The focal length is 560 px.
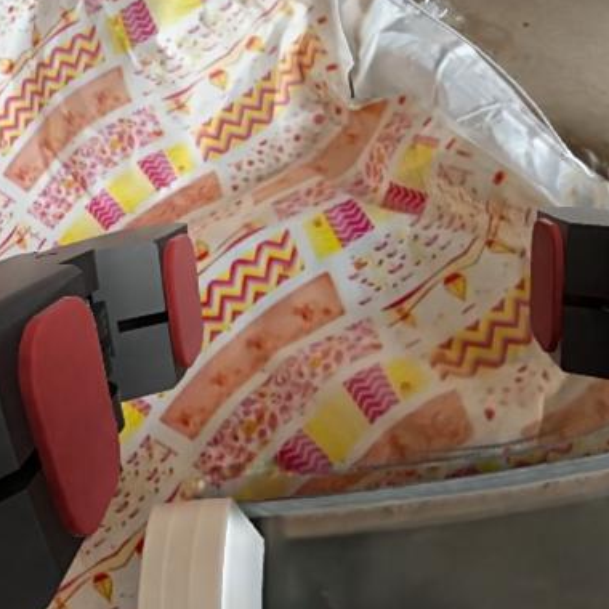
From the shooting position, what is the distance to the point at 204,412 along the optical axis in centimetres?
46.0

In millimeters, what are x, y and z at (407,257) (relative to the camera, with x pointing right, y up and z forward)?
(86, 40, 462)

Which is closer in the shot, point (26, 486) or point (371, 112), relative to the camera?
point (26, 486)

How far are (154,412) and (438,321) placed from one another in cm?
25.4

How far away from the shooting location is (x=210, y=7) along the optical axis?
47.4 centimetres

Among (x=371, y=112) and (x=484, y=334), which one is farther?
(x=371, y=112)

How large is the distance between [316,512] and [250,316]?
0.183 metres

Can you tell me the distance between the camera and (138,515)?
426mm

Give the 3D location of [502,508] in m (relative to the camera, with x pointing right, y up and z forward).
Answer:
(0.130, -0.137, 0.338)

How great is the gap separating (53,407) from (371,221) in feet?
1.386

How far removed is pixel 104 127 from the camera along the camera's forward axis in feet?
1.774

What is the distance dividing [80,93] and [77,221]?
0.142 metres

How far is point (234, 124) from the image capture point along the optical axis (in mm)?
563

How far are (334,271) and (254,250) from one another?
0.245 feet

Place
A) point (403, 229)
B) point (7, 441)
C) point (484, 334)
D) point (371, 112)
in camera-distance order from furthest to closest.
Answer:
point (371, 112)
point (403, 229)
point (484, 334)
point (7, 441)

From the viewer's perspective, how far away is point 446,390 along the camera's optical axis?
397 millimetres

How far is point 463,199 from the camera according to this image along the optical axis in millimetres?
447

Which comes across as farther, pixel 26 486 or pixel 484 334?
pixel 484 334

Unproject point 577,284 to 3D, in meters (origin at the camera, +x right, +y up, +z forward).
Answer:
(0.064, 0.005, 0.121)

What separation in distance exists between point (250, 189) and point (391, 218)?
0.172 metres

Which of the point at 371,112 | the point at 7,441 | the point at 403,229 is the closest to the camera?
the point at 7,441

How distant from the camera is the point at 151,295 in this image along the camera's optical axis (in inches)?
5.21

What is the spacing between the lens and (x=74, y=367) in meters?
0.080
